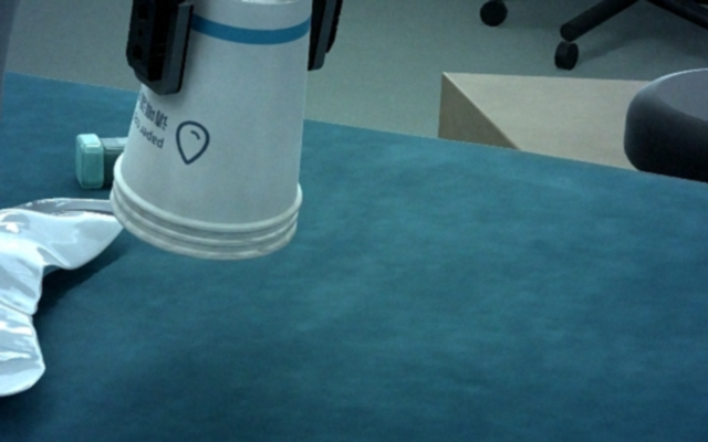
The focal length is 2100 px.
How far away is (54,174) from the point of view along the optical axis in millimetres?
1072

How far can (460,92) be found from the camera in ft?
8.606

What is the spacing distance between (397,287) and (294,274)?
0.048 m

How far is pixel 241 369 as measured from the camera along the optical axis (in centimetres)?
84.4

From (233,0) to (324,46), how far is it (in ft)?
0.202

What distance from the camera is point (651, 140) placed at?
6.313 ft

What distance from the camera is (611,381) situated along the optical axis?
0.850 metres

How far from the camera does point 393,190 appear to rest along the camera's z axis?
107.3cm

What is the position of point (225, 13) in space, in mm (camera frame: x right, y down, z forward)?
(-46, -74, 752)

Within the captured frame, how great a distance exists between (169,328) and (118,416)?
0.091 metres

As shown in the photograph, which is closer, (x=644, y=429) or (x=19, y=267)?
(x=644, y=429)

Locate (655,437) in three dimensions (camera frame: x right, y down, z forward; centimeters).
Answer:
(11.5, 8.3, 80.2)

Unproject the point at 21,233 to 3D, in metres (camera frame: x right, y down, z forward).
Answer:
(-0.143, 0.005, 0.903)

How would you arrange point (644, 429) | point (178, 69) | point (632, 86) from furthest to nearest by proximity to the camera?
1. point (632, 86)
2. point (644, 429)
3. point (178, 69)

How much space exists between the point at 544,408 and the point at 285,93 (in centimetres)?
16.4

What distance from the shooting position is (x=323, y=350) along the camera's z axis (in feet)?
2.844

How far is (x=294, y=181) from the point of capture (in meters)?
0.803

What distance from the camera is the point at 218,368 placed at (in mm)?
844

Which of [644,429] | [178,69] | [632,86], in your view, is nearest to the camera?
[178,69]

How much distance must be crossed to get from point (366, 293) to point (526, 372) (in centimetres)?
10.5

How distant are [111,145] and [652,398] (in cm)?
34.3

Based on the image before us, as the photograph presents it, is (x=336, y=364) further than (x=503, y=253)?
No

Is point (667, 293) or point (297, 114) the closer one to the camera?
point (297, 114)
